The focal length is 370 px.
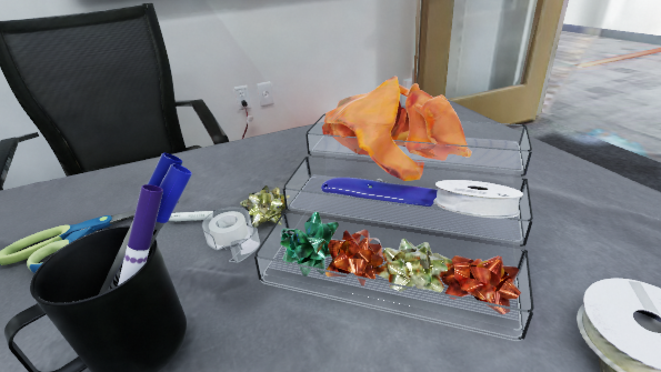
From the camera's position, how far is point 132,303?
0.256 m

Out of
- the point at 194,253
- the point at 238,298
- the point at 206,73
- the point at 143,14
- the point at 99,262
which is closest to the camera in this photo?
the point at 99,262

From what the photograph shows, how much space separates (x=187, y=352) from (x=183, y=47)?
1633 millimetres

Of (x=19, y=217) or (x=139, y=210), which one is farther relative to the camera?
(x=19, y=217)

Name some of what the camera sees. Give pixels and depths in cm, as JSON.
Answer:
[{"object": "black mug", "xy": [133, 313], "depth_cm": 25.9}, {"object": "white ribbon spool", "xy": [481, 197], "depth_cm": 33.2}, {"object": "chair", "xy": [78, 102], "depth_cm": 114.7}, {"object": "orange cloth", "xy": [368, 121], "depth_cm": 41.8}, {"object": "green bow", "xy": [303, 243], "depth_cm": 37.1}]

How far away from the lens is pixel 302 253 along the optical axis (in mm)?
359

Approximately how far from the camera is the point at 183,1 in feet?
5.163

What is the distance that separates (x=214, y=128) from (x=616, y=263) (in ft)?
3.273

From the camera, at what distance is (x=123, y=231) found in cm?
30.4

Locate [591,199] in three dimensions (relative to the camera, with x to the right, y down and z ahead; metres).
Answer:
(0.332, 0.017, 0.467)

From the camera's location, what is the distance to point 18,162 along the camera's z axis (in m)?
1.630

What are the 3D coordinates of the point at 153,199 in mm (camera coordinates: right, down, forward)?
(-120, 9, 249)

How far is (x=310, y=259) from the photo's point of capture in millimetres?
380

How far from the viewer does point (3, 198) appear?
0.575 m

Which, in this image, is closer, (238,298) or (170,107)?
(238,298)

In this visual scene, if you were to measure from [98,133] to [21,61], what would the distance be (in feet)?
0.888

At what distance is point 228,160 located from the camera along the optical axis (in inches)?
25.00

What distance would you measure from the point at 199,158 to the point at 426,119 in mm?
421
